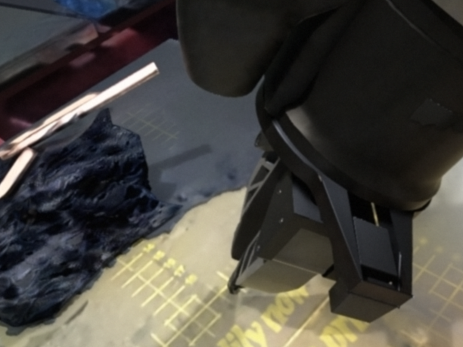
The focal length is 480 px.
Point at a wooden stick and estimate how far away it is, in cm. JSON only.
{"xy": [23, 166], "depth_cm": 27.9}
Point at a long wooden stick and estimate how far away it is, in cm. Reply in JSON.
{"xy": [57, 123], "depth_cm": 29.4}
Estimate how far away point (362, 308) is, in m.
0.150
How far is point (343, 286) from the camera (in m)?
0.148
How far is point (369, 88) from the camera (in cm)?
14.3
